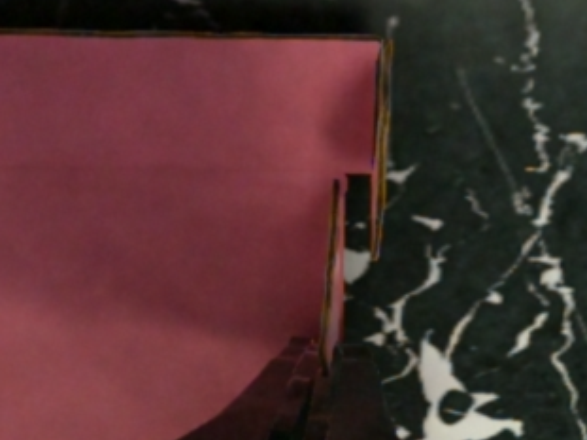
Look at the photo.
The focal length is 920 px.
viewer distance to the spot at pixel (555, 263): 151 mm
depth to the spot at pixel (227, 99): 122 mm
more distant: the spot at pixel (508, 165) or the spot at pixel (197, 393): the spot at pixel (197, 393)
